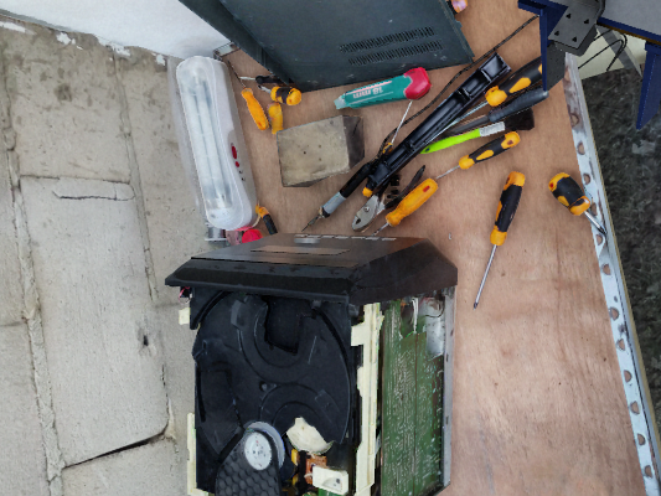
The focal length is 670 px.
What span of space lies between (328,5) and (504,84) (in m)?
0.259

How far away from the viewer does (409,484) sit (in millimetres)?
867

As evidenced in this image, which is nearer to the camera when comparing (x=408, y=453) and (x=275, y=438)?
(x=275, y=438)

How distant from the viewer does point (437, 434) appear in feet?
3.085

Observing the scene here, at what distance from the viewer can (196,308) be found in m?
0.858

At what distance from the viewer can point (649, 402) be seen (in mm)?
1467

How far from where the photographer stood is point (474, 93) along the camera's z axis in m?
0.932

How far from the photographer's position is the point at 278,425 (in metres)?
0.789

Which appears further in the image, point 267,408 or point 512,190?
point 512,190

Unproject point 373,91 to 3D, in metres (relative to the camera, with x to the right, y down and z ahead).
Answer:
(0.065, -0.236, 1.003)

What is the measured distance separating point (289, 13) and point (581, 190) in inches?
17.99

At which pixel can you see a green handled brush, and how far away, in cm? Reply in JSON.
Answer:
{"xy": [517, 119], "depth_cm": 90.3}

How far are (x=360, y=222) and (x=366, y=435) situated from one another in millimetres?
379

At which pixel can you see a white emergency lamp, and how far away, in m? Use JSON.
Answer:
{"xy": [228, 156], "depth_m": 1.109}

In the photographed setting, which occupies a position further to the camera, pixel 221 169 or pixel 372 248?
pixel 221 169

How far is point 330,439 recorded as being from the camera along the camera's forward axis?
2.464 feet

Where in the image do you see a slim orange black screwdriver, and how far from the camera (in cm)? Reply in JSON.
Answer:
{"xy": [495, 150], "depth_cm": 90.7}

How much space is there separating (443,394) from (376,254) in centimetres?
27.5

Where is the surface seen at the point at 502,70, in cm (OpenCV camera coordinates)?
(23.6, -24.4, 91.3)

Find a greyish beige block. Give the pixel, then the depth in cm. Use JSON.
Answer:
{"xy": [320, 154], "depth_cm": 99.8}

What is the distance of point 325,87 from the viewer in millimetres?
1068
